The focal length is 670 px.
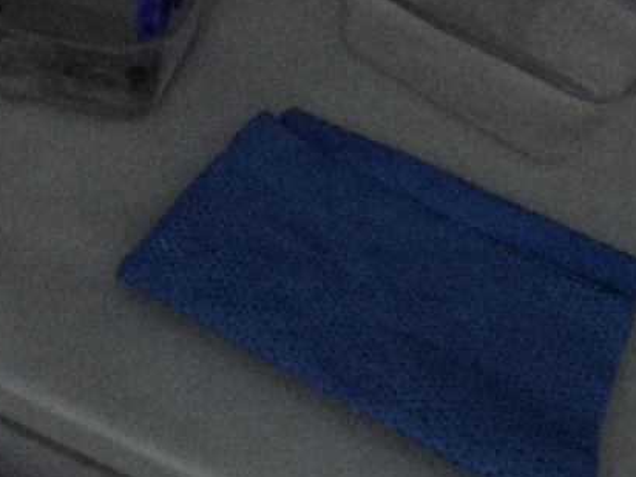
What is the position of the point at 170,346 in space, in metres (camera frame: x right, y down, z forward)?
(-0.056, 0.041, 0.257)

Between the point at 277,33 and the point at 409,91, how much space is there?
0.279 ft

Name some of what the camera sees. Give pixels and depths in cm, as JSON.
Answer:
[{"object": "blue folded cloth", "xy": [377, 266], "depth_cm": 28.6}]

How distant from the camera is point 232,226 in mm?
280

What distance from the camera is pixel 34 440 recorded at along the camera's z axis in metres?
0.290

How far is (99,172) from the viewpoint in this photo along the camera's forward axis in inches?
12.16

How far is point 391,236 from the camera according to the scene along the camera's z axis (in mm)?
298

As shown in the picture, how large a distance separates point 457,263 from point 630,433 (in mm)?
97

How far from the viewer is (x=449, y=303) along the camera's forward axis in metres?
0.277

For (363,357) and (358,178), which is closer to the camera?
(363,357)

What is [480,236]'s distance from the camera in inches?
11.96

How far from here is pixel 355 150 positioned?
32.7 centimetres

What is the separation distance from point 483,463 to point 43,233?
0.196 metres

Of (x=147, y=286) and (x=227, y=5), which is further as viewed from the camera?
(x=227, y=5)

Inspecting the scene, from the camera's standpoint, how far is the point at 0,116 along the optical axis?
323 millimetres

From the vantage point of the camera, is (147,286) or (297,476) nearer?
(297,476)

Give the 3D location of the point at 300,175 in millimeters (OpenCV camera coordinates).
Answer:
(-8, -28, 307)

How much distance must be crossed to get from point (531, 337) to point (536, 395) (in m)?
0.027
